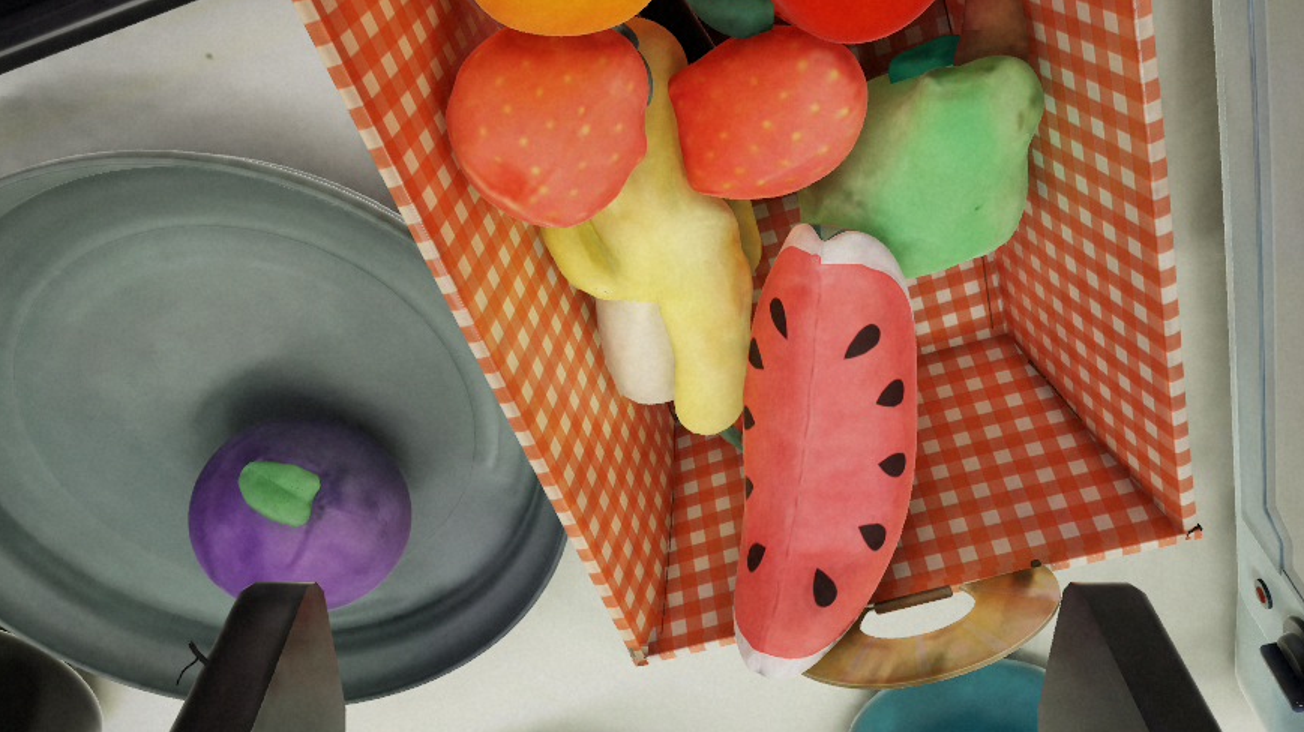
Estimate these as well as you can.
[request] Jaw opening for the plush strawberry near (727, 104)?
A. 2.0 inches B. 4.1 inches
[reply] A
[request] Please tell me the depth of the watermelon toy near (839, 432) as seen from the camera.
A. 12.3 inches B. 6.5 inches
[reply] A
[request] Width of the watermelon toy near (839, 432) please.
A. 2.0 inches B. 3.5 inches
[reply] A
[request] The purple toy fruit near (335, 518) — depth?
A. 31.6 inches B. 67.8 inches C. 14.7 inches
[reply] C
